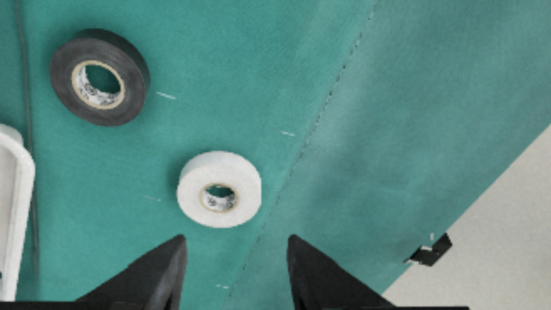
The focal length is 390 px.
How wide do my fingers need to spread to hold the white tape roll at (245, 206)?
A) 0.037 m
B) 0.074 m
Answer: B)
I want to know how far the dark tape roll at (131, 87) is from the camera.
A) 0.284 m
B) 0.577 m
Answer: A)
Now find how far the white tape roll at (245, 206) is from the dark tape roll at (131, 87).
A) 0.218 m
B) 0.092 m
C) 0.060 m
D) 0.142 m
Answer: D)
